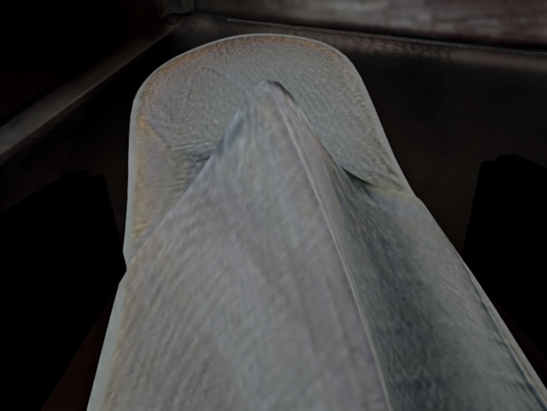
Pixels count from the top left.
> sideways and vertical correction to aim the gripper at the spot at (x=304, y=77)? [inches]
Right 0.5 inches, then up 0.6 inches.
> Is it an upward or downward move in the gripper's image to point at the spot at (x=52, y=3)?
Up.
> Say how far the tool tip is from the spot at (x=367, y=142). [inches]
3.4 inches.
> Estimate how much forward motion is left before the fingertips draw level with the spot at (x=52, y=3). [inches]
6.9 inches.
